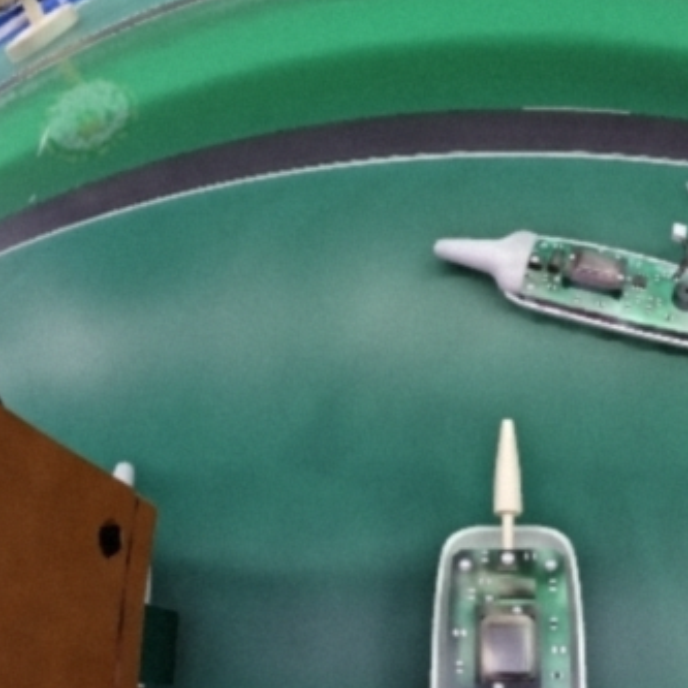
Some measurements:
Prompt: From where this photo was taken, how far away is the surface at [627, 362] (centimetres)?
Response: 16.3 cm

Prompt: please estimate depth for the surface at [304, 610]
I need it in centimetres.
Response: 15.0 cm

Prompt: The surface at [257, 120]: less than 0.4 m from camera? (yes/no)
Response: yes

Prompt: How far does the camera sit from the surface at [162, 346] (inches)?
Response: 8.9 in

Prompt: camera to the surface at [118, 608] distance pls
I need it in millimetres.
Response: 68 mm

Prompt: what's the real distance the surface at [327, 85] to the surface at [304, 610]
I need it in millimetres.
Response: 278 mm

